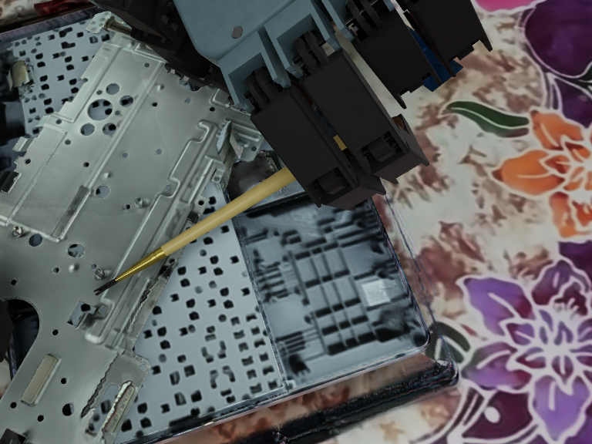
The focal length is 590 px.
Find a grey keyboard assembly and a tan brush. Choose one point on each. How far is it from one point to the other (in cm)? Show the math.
Grey keyboard assembly: at (252, 323), depth ≈ 32.2 cm
Tan brush: at (220, 214), depth ≈ 33.8 cm
Difference across the image ≈ 6.3 cm
Depth difference = 33.8 - 32.2 = 1.6 cm
Total distance = √(difference across the image² + depth difference²) = √(6.3² + 1.6²) = 6.5 cm
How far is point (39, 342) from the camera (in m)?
0.323
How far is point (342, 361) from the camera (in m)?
0.315
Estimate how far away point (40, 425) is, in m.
0.306
